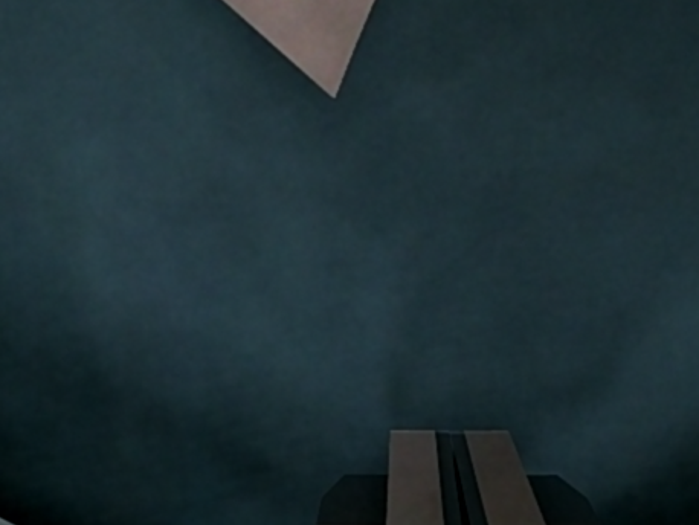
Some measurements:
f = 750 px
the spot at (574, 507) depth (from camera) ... 0.08 m.
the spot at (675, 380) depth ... 0.10 m.
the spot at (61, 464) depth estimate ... 0.10 m.
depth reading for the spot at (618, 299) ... 0.09 m.
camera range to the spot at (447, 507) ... 0.07 m.
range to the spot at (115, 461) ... 0.10 m.
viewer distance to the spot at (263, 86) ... 0.09 m.
